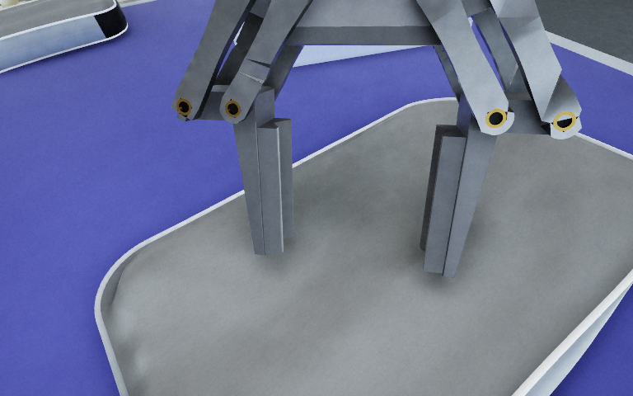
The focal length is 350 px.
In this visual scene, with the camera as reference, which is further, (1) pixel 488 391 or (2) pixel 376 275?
(2) pixel 376 275

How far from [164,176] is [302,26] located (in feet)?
0.613

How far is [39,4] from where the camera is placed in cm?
48.4

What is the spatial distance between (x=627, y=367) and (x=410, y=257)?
99 millimetres

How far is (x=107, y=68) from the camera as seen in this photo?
1.329 feet

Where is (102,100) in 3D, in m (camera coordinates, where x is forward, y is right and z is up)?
(0.351, -0.216, 0.098)

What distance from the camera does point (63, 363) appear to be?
0.168 m

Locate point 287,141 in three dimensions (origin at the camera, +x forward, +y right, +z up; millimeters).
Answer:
(149, -13, 24)

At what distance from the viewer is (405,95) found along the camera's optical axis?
31.2 centimetres

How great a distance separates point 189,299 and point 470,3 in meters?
0.155

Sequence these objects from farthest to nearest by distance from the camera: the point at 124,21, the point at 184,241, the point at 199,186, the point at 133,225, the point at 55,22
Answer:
1. the point at 124,21
2. the point at 55,22
3. the point at 199,186
4. the point at 133,225
5. the point at 184,241

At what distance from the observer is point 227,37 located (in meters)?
0.116

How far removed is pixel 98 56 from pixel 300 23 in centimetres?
43.0

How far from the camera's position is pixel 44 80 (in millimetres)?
395

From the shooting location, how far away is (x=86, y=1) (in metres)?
0.464

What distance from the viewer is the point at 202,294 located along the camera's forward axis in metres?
0.158

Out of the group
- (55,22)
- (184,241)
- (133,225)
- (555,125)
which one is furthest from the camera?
(55,22)

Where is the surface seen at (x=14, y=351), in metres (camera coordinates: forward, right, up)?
(0.174, -0.151, -0.077)

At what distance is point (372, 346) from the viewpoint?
5.30 inches

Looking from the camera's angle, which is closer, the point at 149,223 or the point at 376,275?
the point at 376,275

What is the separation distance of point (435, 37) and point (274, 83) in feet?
0.221

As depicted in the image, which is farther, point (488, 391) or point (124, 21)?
point (124, 21)

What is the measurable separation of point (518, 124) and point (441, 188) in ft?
0.104
